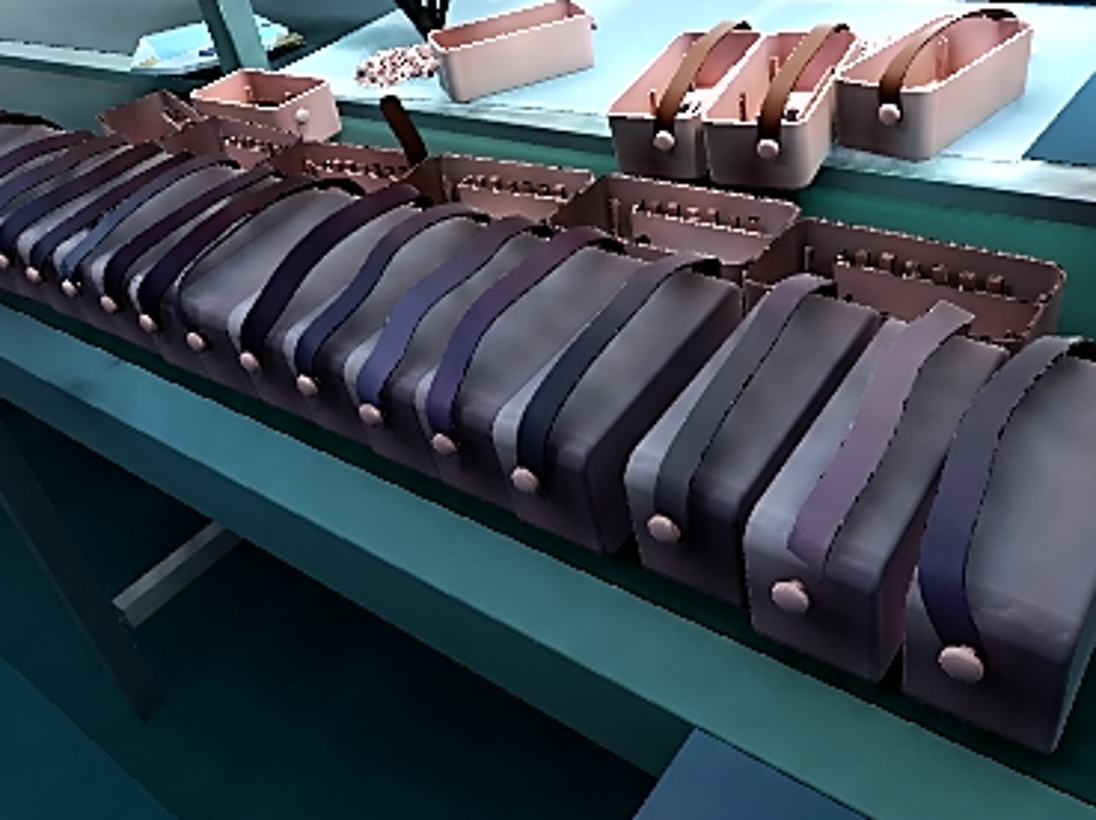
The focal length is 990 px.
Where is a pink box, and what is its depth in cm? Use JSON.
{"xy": [497, 66], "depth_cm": 105.6}
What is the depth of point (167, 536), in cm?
170.5
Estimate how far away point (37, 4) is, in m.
2.01
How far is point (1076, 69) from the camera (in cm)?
87.1
